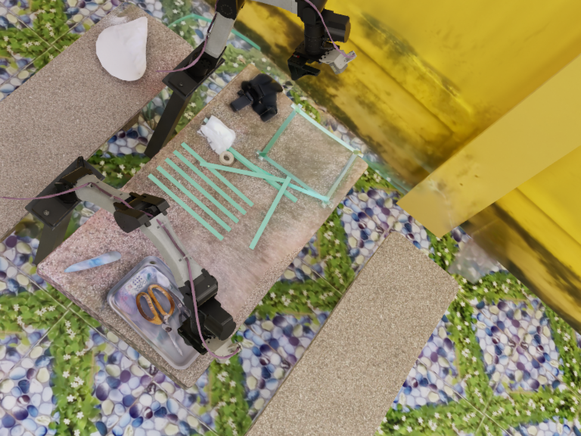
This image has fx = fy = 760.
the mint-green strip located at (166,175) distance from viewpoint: 229 centimetres
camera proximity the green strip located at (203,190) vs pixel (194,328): Pixel (194,328)
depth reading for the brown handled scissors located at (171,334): 209 centimetres
